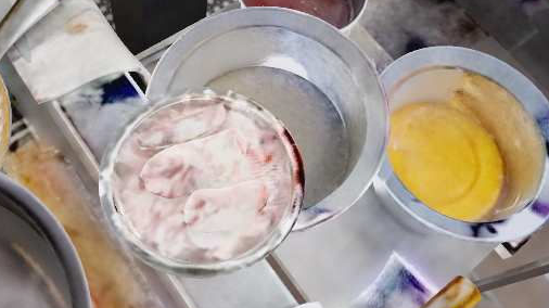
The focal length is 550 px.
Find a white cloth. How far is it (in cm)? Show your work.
Pixel: (98, 51)
Endpoints: (30, 92), (112, 30)
Size in the image = sqrt((112 - 30)^2 + (92 - 30)^2) = 103 px
Real size ≈ 10.4 cm
Depth = focal length * real size / size in the image = 550 * 10.4 / 103 = 55.5 cm
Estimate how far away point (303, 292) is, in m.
0.748
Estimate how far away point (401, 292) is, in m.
0.761
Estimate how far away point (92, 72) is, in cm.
53.2
